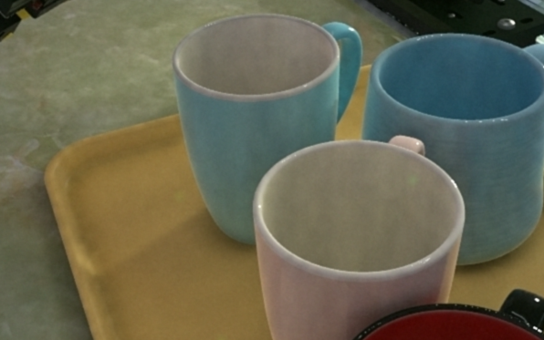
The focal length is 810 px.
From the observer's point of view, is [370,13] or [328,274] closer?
[328,274]

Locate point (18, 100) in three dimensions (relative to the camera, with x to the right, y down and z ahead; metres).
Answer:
(-0.179, -0.049, 0.570)

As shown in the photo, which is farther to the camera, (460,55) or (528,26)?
(528,26)

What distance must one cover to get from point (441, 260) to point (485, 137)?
0.11 meters

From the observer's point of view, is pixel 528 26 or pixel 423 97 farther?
pixel 528 26

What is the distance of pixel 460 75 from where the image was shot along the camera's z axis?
1.475 feet

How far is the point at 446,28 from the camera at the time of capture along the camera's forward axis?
1.946ft

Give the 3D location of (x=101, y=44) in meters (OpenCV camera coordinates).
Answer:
(-0.133, -0.098, 0.631)

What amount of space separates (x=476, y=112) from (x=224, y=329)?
0.628 feet

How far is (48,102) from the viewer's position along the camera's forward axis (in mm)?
567

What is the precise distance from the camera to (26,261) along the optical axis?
442mm

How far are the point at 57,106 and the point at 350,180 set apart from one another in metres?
0.29

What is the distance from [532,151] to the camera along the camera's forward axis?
1.279 feet

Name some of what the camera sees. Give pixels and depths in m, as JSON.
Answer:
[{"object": "light blue cup", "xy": [230, 96], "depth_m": 0.366}]

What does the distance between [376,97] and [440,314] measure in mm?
139

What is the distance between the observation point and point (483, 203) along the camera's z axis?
1.291 ft

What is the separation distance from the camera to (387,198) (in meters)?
0.35

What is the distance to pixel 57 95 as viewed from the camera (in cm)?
57.4
